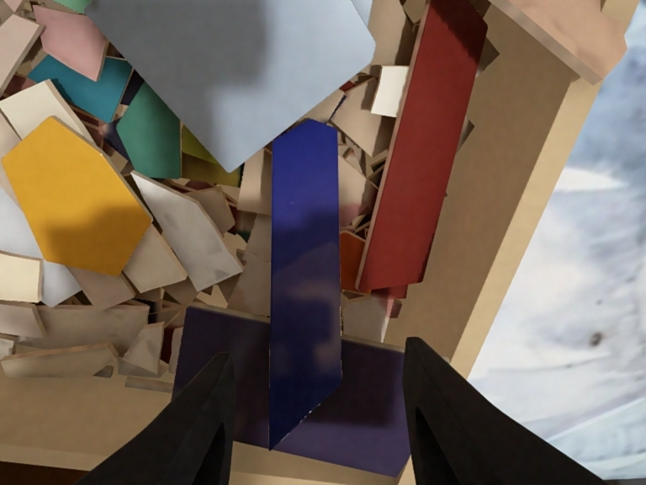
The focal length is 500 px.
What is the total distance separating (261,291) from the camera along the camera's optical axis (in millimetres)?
232

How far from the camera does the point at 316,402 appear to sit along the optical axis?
0.507 feet

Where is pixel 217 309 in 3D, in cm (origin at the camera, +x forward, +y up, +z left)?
(16.2, -2.2, 3.4)

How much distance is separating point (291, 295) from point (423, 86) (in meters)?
0.084

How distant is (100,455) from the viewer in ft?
0.619

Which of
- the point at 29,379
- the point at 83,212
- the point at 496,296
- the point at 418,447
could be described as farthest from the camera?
the point at 29,379

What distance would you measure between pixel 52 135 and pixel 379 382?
0.468 ft

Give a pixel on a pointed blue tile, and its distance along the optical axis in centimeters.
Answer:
(293, 351), 15.6 centimeters

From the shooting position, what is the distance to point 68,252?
19.4cm

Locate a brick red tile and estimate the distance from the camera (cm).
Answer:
(424,122), 17.7 cm

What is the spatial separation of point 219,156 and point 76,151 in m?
0.053

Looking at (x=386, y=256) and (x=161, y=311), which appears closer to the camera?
(x=386, y=256)

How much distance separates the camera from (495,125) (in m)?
0.175

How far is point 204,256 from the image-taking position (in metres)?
0.215

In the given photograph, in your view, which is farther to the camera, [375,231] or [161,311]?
[161,311]

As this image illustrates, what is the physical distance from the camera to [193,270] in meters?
0.218

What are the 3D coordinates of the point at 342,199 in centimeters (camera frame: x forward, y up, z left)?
(20.5, 1.8, -0.8)

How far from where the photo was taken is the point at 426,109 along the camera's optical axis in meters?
0.175

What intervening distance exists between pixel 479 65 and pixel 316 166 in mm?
75

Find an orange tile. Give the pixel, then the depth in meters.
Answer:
(67, 188), 0.182 meters
